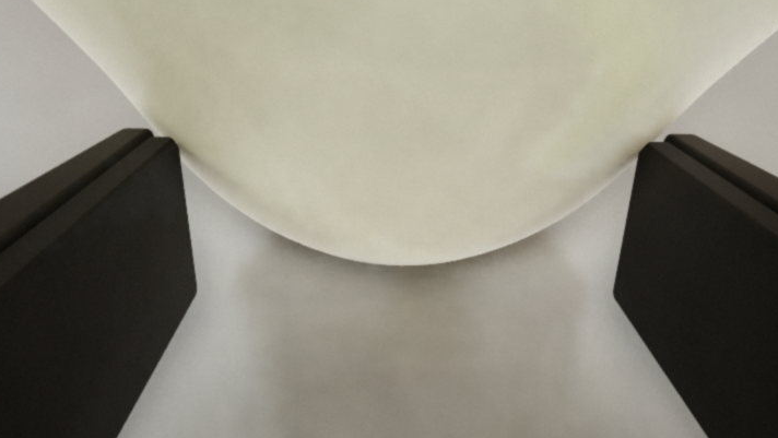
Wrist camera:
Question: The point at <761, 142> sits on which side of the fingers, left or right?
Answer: Right

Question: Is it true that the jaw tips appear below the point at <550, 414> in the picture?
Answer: No

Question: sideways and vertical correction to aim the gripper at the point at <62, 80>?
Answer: 7.1 cm left, 0.7 cm up

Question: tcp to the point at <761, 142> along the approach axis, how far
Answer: 3.9 cm

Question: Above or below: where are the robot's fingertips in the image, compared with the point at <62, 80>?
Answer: Below

